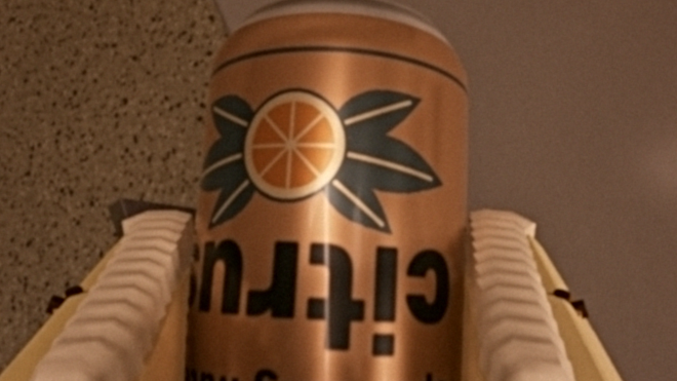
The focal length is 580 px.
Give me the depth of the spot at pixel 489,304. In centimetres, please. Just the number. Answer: 9.7
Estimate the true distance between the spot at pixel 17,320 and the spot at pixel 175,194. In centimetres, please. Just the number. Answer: 58.0
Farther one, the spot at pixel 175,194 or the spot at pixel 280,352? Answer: spot at pixel 175,194
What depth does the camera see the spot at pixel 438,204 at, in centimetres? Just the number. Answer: 12.1
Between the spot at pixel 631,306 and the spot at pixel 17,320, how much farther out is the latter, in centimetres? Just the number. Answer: 136.0
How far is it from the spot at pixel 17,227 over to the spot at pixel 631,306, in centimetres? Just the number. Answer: 170.1
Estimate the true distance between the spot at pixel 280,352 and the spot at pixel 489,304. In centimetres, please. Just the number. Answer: 3.9
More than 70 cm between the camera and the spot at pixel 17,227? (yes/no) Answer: Yes.
